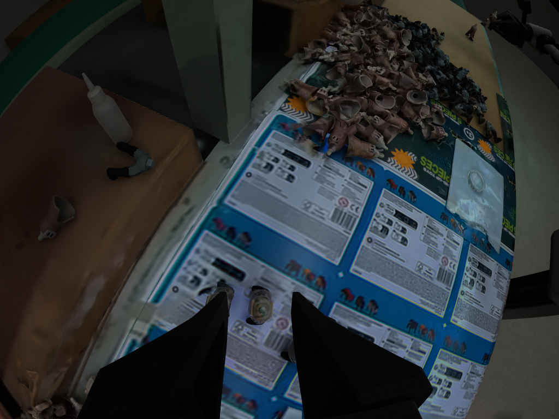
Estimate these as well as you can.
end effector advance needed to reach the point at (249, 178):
6.7 inches.
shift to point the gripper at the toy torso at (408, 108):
Right: 7.9 inches, up: 4.3 inches.
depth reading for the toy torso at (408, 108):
11.7 inches.
